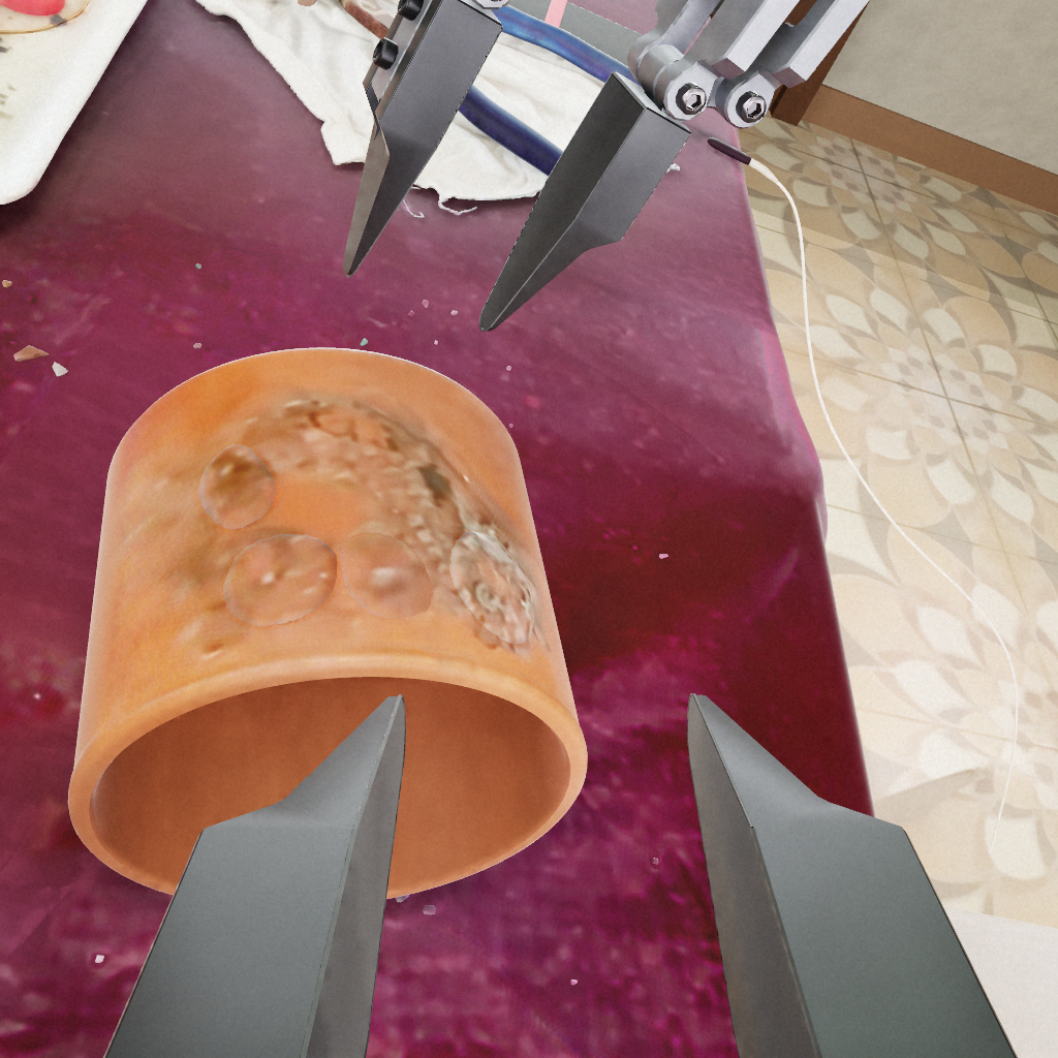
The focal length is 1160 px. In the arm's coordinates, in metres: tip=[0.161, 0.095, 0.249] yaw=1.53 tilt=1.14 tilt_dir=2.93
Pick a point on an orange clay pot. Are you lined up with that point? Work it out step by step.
Orange clay pot: at (417, 447)
Spot straight below the gripper: below the picture
Error right in the picture ≈ 0.002 m
Error up in the picture ≈ 0.126 m
Picture right, in the arm's axes = (cos(yaw), sin(yaw)) = (cos(1.53), sin(1.53)) = (0.041, 0.999)
Picture up, in the arm's axes = (-sin(yaw), cos(yaw)) = (-0.999, 0.041)
Move = error right × picture right + error up × picture up = 0.002 × (0.041, 0.999) + 0.126 × (-0.999, 0.041) = (-0.126, 0.007) m
Goal = tip + move = (0.161, 0.095) + (-0.126, 0.007) = (0.035, 0.102) m
Distance to move = √((-0.126)² + 0.007²) = 0.126 m
Lined up (within 0.02 m)? 0.126 ≥ 0.02, so no
